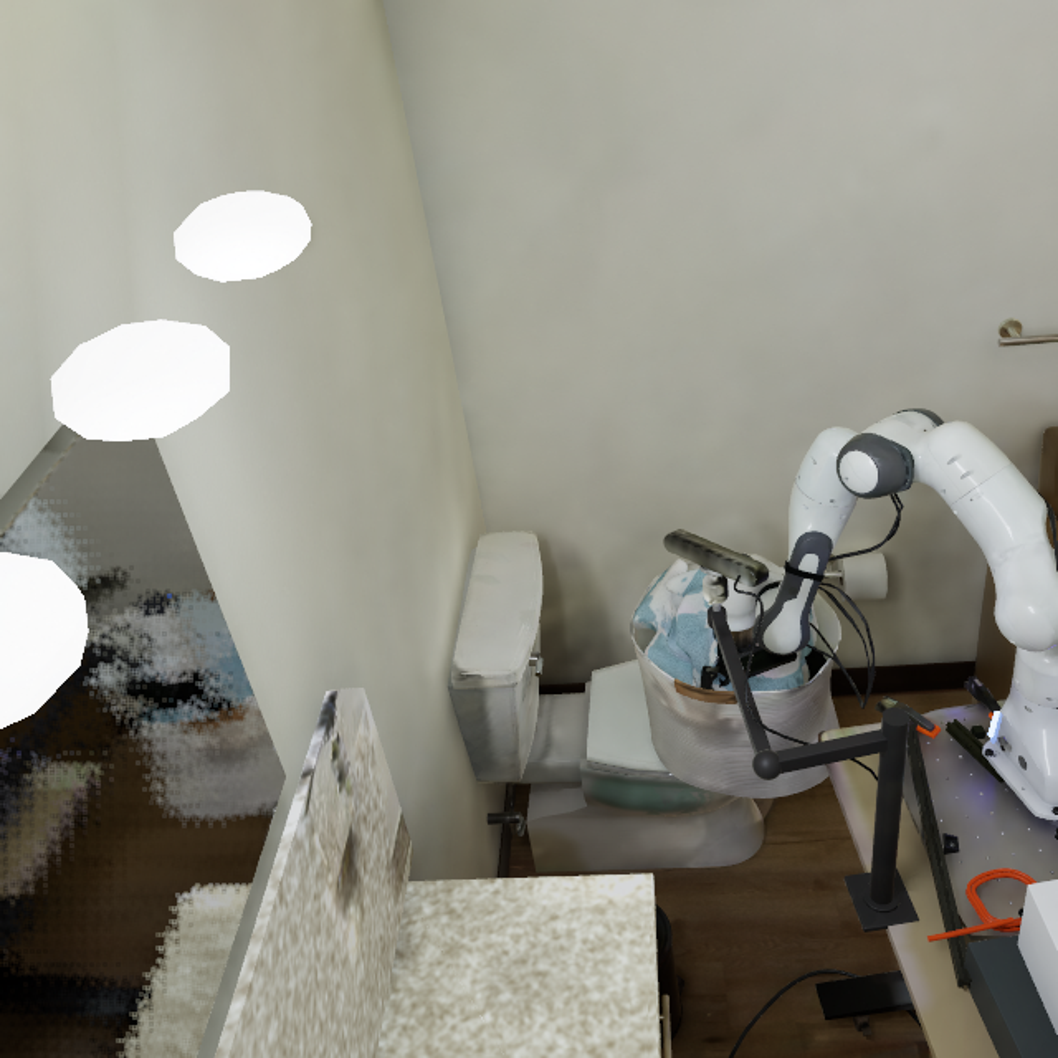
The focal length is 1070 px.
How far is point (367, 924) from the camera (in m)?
1.51
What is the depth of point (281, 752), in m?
1.27
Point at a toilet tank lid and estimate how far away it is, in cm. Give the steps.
Pixel: (513, 567)
Edges: (464, 604), (538, 619)
Apparent span = √((538 - 464)² + (619 - 604)²) = 76 px
Real span ≈ 17.0 cm
Depth = focal length × real span / apparent span = 1070 × 17.0 / 76 = 239.3 cm
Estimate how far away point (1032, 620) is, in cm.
150.3
